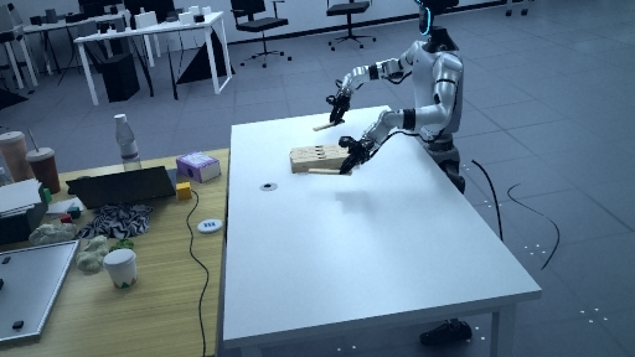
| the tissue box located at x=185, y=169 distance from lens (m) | 1.9 |
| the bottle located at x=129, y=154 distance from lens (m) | 2.0 |
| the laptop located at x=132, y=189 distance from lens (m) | 1.7 |
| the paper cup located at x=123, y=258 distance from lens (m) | 1.3 |
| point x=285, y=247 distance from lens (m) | 1.5 |
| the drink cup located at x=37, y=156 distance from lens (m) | 1.9 |
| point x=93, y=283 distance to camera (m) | 1.4 |
